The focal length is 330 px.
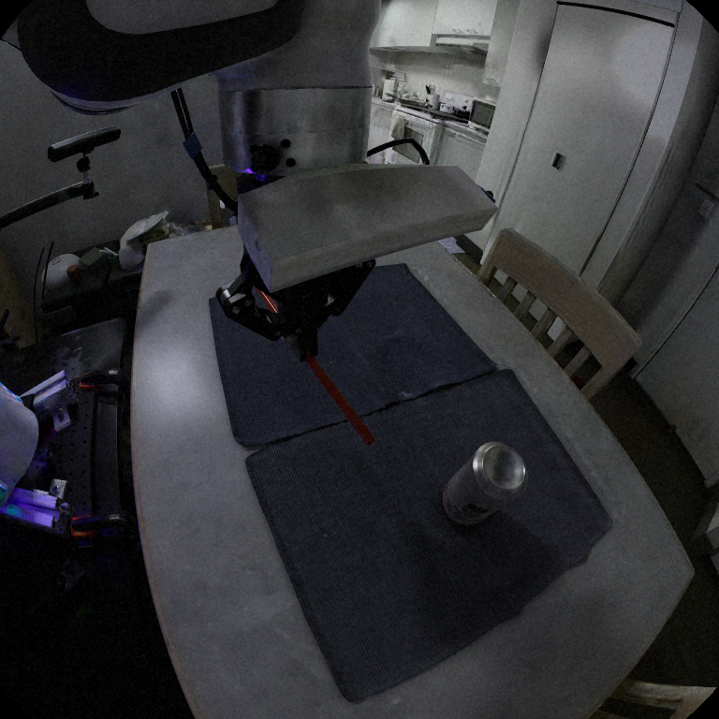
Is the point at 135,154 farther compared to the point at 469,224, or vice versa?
the point at 135,154

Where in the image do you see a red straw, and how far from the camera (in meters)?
(352,419), 0.264 meters

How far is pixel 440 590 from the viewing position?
1.022 feet

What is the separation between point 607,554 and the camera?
337 mm

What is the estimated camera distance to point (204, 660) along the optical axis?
22.5 cm

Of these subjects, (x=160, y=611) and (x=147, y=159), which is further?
(x=147, y=159)

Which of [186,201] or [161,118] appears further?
[186,201]

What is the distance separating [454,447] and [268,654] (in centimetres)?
35.6

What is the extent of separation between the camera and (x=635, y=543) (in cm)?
34.5

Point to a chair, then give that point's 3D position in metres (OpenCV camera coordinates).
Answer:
(550, 272), at (0.424, -0.193, 0.645)

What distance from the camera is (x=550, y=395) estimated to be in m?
0.532

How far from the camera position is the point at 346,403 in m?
0.273

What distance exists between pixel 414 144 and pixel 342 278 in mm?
129

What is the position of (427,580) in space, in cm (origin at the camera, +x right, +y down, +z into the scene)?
(7.7, 25.2, 31.9)

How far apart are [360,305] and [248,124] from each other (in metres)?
0.497

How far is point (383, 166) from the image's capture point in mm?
148

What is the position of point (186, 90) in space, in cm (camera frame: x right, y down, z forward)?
(-74.2, -115.6, 97.2)

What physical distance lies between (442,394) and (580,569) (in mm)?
344

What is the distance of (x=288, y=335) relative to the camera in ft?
0.902
